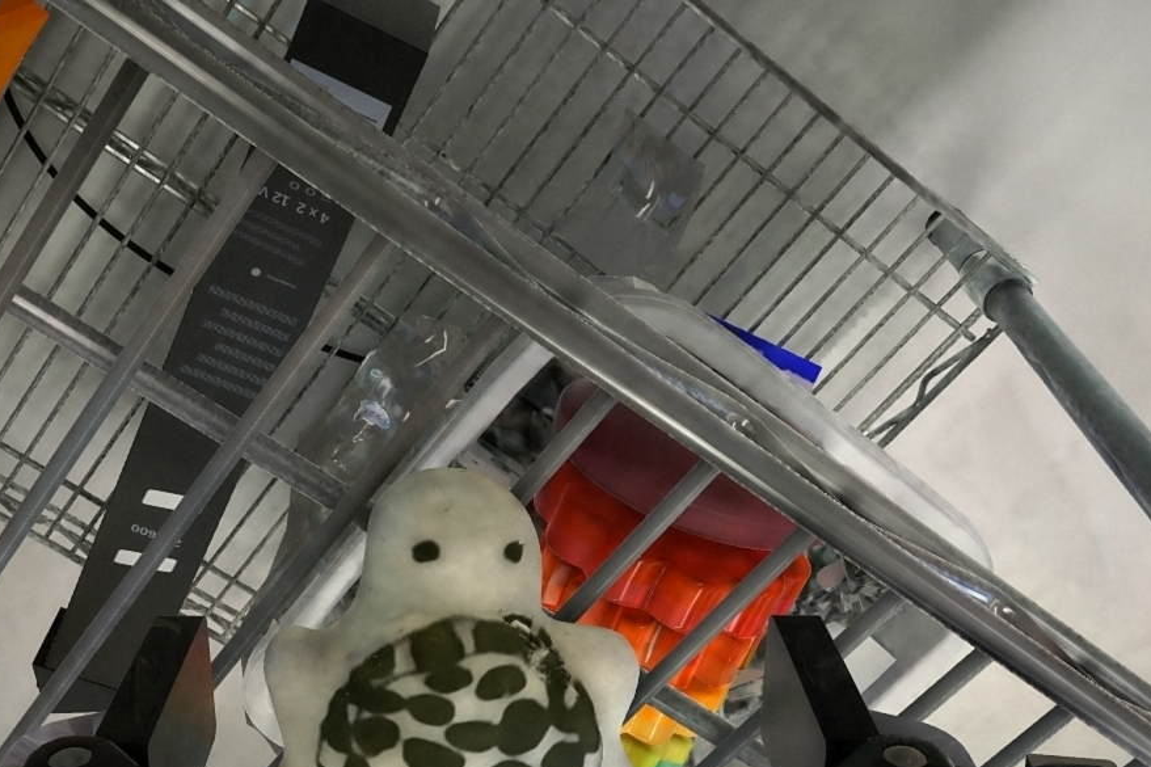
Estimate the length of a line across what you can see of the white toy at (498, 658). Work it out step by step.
Physical span ≈ 5.7 cm
Opposite edges: (264, 678), (633, 647)
Span in pixels = √((633 - 264)² + (678 - 647)²) = 370 px
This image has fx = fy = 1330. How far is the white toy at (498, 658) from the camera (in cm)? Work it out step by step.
Distance = focal length · physical span / span in pixels = 1330 · 5.7 / 370 = 20.5 cm
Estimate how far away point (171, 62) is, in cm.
17.0
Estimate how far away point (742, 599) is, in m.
0.215
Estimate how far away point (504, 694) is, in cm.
19.8
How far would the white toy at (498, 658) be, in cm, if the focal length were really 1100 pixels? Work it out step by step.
Distance = focal length · physical span / span in pixels = 1100 · 5.7 / 370 = 16.9 cm
